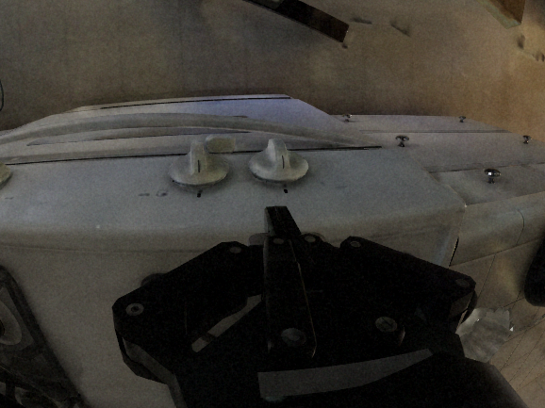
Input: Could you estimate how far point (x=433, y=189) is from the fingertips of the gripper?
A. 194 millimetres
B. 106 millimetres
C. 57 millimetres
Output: A
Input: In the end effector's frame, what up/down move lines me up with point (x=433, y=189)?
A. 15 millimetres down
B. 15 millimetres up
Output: A
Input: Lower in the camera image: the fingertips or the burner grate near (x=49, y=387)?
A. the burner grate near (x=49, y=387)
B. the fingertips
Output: A
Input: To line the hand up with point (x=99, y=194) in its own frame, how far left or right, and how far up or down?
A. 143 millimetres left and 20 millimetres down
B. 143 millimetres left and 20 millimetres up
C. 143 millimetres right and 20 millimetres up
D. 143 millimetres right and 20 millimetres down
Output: A
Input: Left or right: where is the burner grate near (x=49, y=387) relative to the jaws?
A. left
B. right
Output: A
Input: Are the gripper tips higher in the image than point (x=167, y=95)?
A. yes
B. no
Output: B
